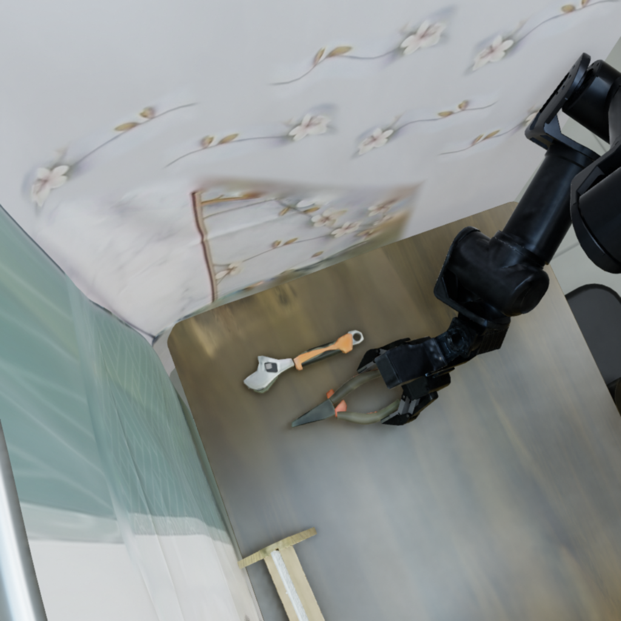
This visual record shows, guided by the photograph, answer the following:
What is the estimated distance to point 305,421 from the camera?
1359mm

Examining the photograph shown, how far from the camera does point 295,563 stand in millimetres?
1321

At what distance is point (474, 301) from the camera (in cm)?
120.1

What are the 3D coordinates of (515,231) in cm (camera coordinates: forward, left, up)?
(116.5, -26.5, 10.1)

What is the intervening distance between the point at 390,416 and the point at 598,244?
542mm

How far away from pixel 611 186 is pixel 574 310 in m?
1.171

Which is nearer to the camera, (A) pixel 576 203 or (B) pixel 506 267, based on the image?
(A) pixel 576 203

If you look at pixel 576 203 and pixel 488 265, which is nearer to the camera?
pixel 576 203

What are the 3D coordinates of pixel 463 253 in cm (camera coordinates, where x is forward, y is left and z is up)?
(119.4, -20.2, 7.5)

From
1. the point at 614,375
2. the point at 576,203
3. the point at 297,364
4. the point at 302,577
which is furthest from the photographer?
the point at 614,375

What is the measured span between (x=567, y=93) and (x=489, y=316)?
299mm

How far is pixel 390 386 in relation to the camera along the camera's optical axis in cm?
118.8

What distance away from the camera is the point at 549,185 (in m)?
1.159

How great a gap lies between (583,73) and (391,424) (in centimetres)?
56.0

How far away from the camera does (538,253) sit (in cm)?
115.6

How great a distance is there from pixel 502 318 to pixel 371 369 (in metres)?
0.246

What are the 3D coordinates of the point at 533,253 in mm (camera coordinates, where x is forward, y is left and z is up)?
(1160, -287, 73)

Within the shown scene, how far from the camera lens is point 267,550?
1.159 m

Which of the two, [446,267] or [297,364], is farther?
[297,364]

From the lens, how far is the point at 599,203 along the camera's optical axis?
34.16 inches

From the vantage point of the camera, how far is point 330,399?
4.467ft

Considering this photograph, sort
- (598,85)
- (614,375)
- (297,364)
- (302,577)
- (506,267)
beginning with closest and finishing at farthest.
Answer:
(598,85)
(506,267)
(302,577)
(297,364)
(614,375)

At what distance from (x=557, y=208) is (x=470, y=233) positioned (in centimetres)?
11.7
